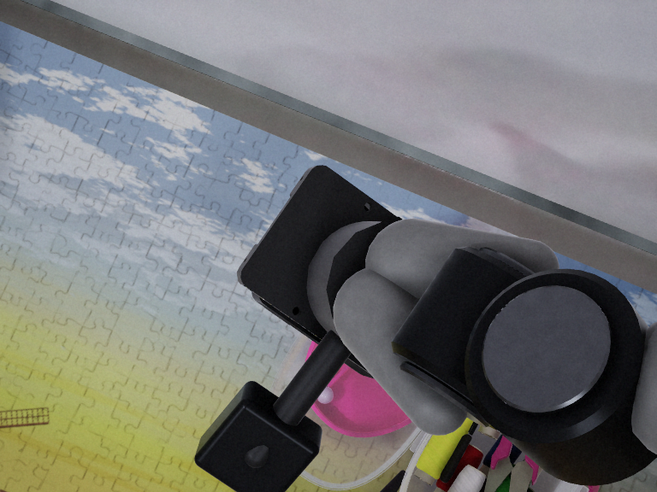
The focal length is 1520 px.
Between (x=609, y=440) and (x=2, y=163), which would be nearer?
(x=609, y=440)

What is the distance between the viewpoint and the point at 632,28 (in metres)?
0.58

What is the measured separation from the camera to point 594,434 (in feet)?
1.66

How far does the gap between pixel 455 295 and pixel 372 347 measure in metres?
0.05

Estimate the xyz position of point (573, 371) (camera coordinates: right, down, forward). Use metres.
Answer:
(0.082, 0.042, 0.507)

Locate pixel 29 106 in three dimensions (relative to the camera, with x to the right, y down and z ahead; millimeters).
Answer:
(-175, -82, 889)

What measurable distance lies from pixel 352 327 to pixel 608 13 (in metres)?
0.16

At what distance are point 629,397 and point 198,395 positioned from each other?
397 mm

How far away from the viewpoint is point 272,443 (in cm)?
66.1

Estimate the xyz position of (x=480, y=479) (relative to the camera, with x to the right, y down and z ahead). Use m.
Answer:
(0.082, 0.127, 0.823)

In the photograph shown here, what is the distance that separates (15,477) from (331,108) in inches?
10.87

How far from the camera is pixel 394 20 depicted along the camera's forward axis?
27.00 inches

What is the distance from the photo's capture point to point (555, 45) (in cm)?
63.5

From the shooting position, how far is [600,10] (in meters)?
0.58

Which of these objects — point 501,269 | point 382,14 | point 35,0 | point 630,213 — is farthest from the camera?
point 35,0

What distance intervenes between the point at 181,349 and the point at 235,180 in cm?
10.3

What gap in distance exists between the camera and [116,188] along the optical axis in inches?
34.66

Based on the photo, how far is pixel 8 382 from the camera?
86.1 centimetres

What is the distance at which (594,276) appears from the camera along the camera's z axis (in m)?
0.53

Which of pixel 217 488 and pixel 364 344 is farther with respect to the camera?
pixel 217 488

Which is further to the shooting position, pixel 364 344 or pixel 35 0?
pixel 35 0

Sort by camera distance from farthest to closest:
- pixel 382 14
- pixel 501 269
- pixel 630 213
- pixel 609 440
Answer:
pixel 630 213
pixel 382 14
pixel 501 269
pixel 609 440

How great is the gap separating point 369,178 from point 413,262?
0.897 ft
